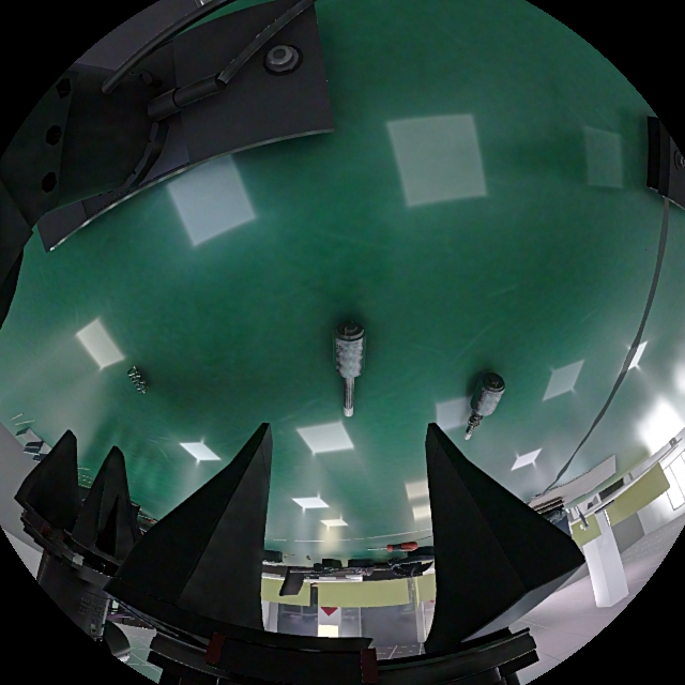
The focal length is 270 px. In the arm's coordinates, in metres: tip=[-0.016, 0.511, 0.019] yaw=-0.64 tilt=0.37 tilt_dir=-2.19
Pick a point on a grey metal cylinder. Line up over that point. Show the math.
Grey metal cylinder: pixel (352, 355)
Going straight down, the gripper lands at: (346, 352)
Gap right in the image ≈ 0.003 m
Gap up in the image ≈ -0.003 m
Image right, in the arm's axes = (cos(yaw), sin(yaw)) = (cos(-0.64), sin(-0.64)) = (0.802, -0.597)
Image up, in the arm's axes = (-sin(yaw), cos(yaw)) = (0.597, 0.802)
Move = gap right × image right + gap up × image up = 0.003 × (0.802, -0.597) + (-0.003) × (0.597, 0.802) = (0.001, -0.004) m
New position = tip + move = (-0.016, 0.511) + (0.001, -0.004) = (-0.015, 0.507) m
Length of the move = √(0.001² + (-0.004)²) = 0.004 m
Already lined up (within 0.02 m)? 0.004 < 0.02, so yes
